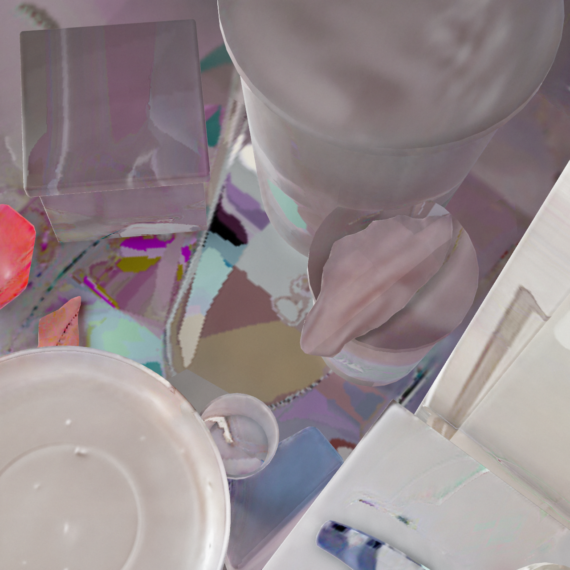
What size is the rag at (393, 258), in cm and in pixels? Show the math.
Actual size ≈ 23.1 cm
Opposite edges: (305, 318), (451, 220)
Size in pixels = √((451 − 305)² + (318 − 220)²) = 176 px
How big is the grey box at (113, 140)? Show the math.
Actual size ≈ 31.8 cm
Opposite edges: (105, 25), (121, 237)
Size in pixels = √((121 − 105)² + (237 − 25)²) = 213 px
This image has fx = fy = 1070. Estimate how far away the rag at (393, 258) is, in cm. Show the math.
Depth = focal length × actual size ÷ size in pixels = 1070 × 23.1 ÷ 176 = 140.4 cm
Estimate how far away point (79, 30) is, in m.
1.515
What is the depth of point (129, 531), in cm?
116.2
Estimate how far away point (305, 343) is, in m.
1.312
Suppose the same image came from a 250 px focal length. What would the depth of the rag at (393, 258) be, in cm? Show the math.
Depth = focal length × actual size ÷ size in pixels = 250 × 23.1 ÷ 176 = 32.8 cm
